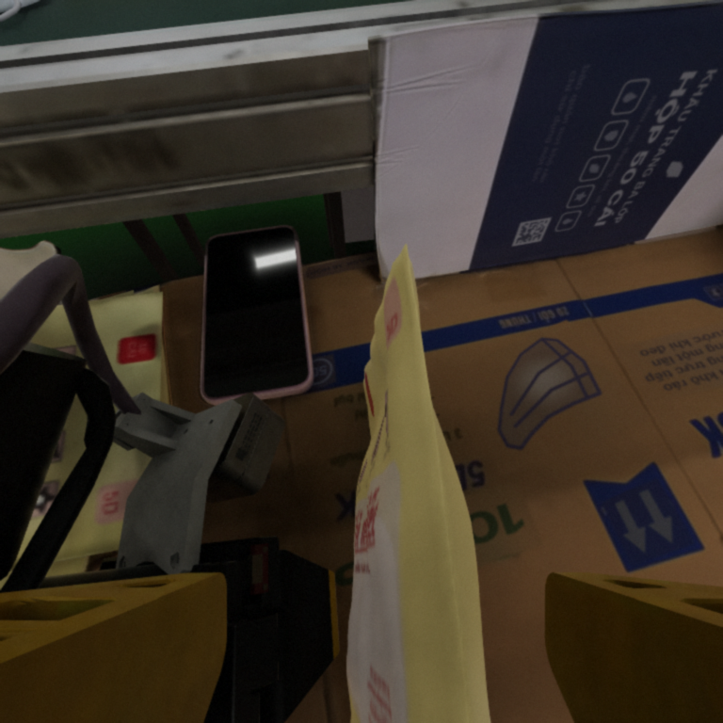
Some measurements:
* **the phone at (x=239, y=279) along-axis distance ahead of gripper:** 26.8 cm
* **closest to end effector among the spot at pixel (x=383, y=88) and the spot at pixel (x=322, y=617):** the spot at pixel (x=322, y=617)
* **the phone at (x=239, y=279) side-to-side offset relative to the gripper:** 10.2 cm to the left
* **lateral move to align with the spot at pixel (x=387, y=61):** 0.9 cm to the right
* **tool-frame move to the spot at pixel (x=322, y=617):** 2.1 cm to the left, 8.0 cm down and 11.6 cm forward
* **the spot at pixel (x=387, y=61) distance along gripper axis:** 13.9 cm
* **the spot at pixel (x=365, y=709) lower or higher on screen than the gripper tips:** lower
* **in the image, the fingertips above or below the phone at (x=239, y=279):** below
